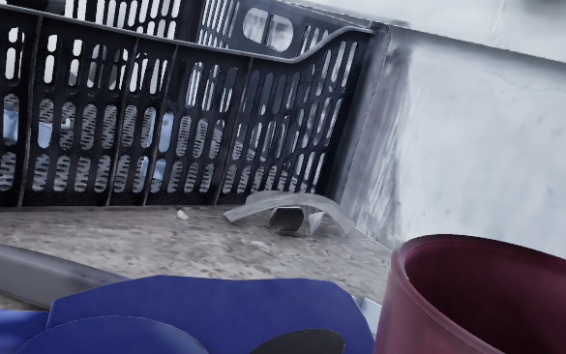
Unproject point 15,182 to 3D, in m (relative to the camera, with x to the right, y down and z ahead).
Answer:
(-0.195, 0.004, 0.421)

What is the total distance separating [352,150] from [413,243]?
1.465 ft

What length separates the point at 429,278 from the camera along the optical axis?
0.528ft

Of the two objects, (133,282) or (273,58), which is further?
(273,58)

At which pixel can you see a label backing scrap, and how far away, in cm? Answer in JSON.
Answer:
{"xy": [342, 220], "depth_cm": 53.4}

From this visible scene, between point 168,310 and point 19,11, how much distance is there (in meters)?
0.238

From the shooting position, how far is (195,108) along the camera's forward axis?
48.1 cm

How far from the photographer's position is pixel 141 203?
48.6 cm

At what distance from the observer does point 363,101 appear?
0.574 meters

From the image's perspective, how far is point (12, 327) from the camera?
0.239m

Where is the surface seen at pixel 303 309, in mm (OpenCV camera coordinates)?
(10, 64, 277)

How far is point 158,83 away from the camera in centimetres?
85.4

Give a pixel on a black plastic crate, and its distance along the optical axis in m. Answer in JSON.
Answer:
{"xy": [269, 77], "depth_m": 0.701}

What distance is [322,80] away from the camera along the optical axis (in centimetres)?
62.7

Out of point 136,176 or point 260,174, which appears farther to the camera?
point 260,174

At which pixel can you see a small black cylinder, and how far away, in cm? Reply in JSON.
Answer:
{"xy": [283, 216], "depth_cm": 50.0}

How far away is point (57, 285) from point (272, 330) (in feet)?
0.409

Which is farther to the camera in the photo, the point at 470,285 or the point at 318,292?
the point at 318,292

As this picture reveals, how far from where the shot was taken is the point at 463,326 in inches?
6.75
